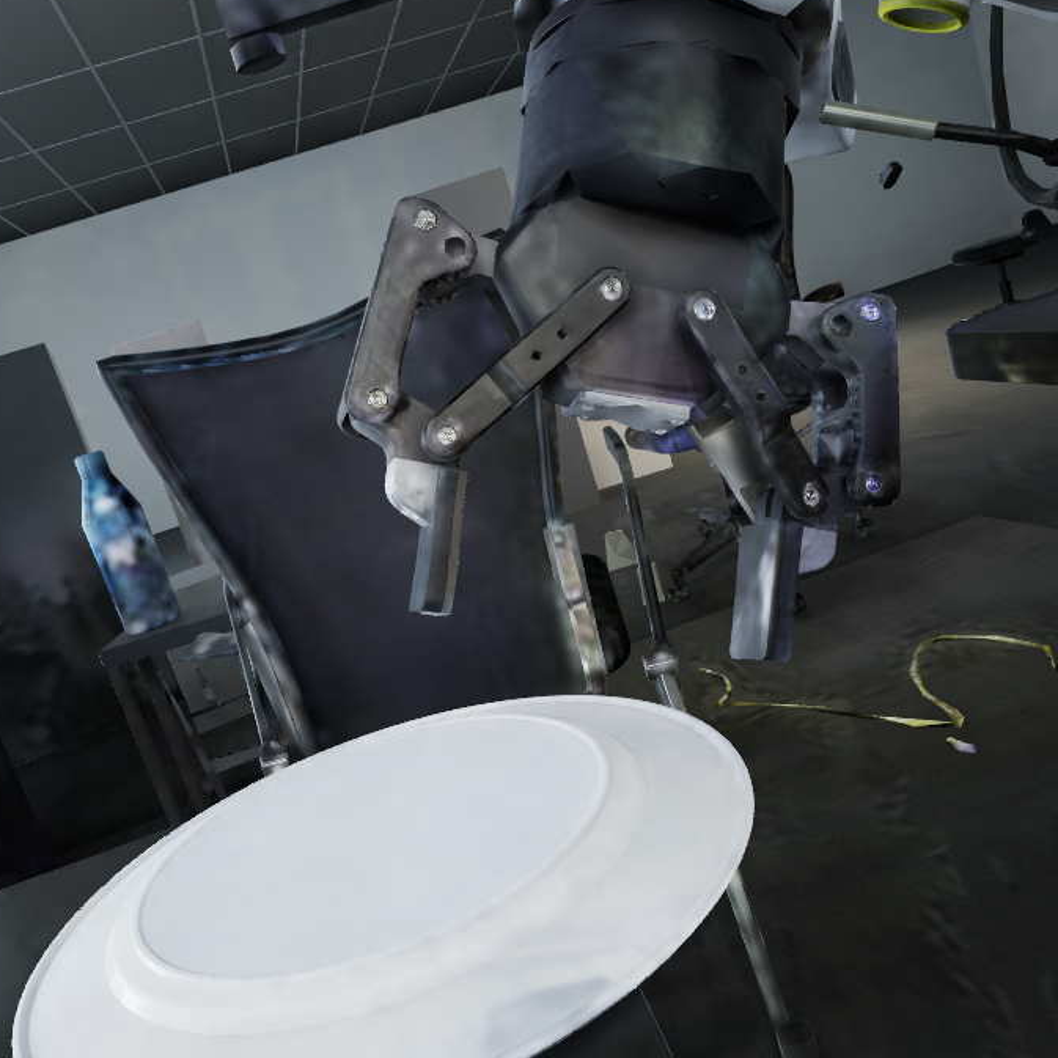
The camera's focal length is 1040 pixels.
Input: Which is closer: the blue bottle at pixel (109, 497), the white plate at pixel (321, 901)?
Output: white plate
Input: Any idea how wide the blue bottle at pixel (109, 497) is? [m] Leave out the unit.
Output: 0.123
Input: What length does the blue bottle at pixel (109, 497) have? [m] Leave out the unit.
Output: 0.378
Input: Now find how far the white plate at pixel (321, 901) is from the blue bottle at pixel (109, 497). [m] Leave out the unit.
Output: 1.981
